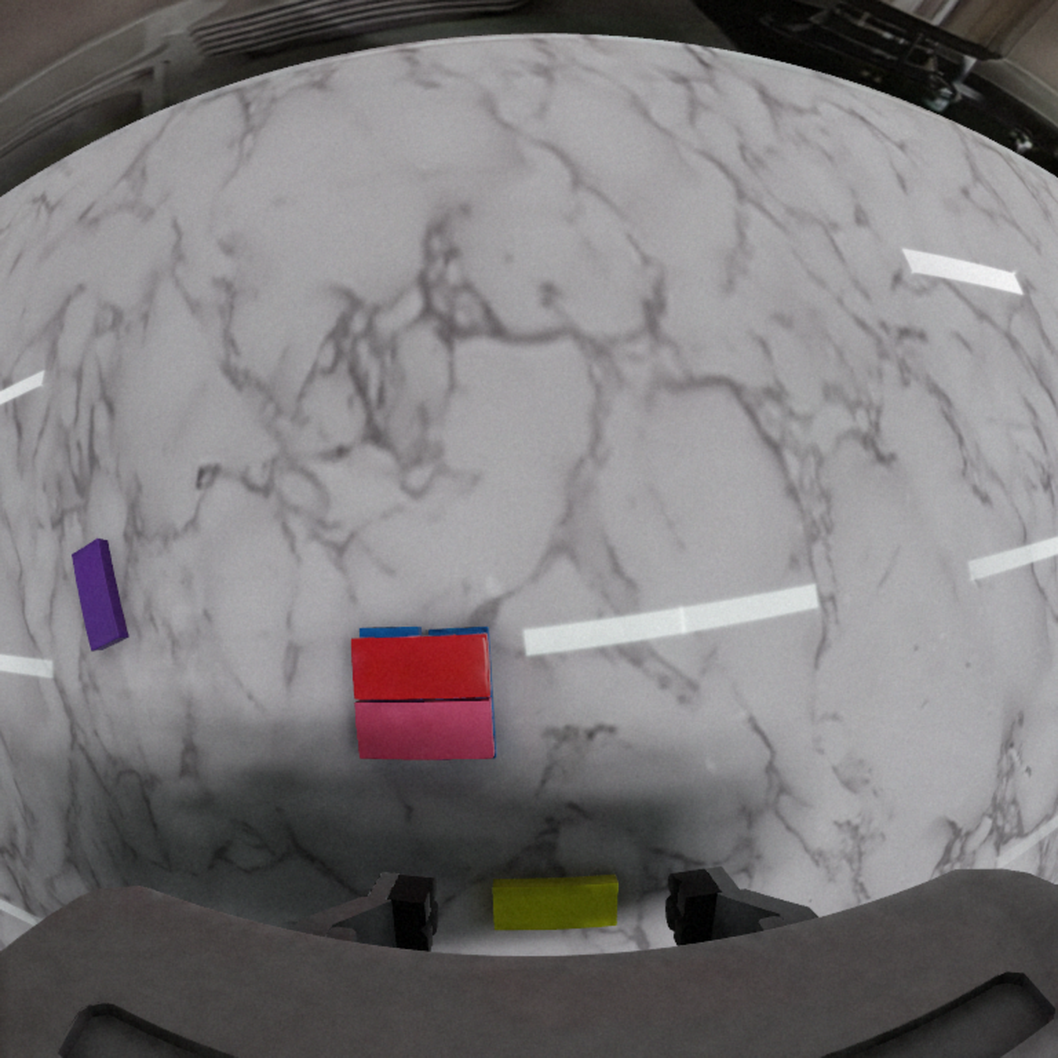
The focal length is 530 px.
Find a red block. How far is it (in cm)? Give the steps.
Pixel: (458, 674)
Edges: (420, 636), (421, 698)
Apparent size = √((421 − 420)² + (698 − 636)²) = 62 px
Actual size ≈ 1.9 cm
Depth = focal length × actual size ÷ apparent size = 530 × 1.9 ÷ 62 = 16.2 cm
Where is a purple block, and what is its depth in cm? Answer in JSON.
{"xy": [106, 628], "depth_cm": 16.2}
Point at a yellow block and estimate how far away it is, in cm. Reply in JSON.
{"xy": [594, 905], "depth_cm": 14.9}
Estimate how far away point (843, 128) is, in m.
0.213
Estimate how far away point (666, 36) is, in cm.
25.8
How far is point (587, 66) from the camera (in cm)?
21.6
